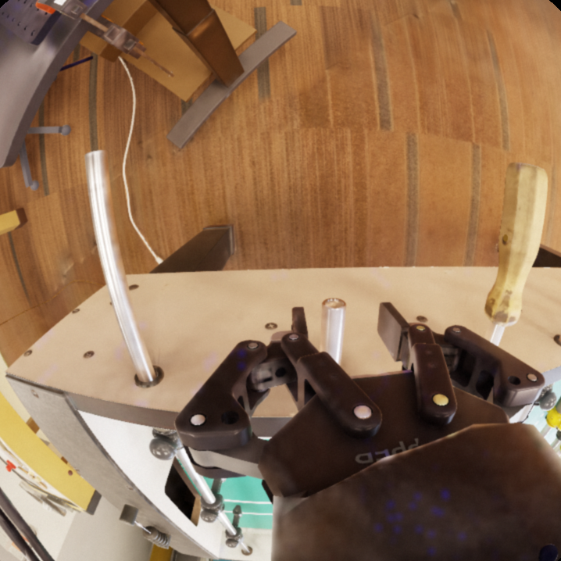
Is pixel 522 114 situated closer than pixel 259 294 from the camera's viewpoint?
No

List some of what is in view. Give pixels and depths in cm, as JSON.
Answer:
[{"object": "rod", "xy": [514, 219], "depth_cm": 13.7}]

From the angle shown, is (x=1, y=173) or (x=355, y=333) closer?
(x=355, y=333)

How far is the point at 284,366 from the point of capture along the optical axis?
11.7cm

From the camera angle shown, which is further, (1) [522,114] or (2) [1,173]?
(2) [1,173]

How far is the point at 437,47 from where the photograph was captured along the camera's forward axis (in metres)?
0.660

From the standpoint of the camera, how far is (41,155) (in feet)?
2.723

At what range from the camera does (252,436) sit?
0.076 m

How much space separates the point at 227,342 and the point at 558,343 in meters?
0.378

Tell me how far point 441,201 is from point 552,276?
62.4 cm

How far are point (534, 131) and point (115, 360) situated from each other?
5.457ft

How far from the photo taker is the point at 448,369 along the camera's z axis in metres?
0.112

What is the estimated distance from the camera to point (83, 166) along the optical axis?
0.870 m

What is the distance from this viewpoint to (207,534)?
1.373ft

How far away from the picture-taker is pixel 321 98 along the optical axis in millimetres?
791

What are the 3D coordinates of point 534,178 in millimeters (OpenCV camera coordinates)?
(173, -70, 117)

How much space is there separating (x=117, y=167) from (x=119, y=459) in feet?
3.408

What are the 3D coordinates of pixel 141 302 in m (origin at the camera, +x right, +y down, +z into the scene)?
(-0.191, 0.030, 0.336)
